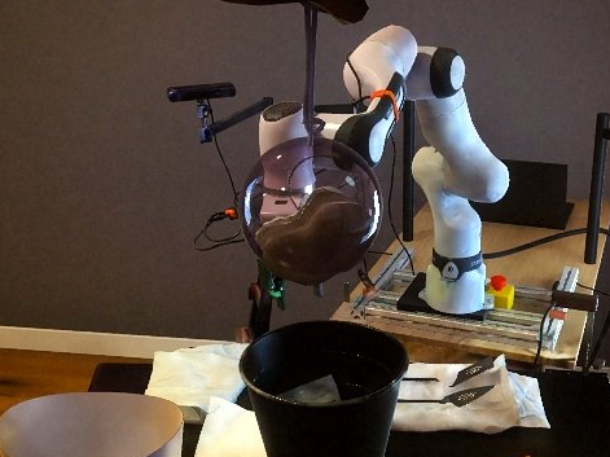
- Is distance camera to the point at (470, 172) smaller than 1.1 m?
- Nope.
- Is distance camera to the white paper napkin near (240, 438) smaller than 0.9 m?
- Nope.
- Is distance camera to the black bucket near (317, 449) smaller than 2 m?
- Yep.
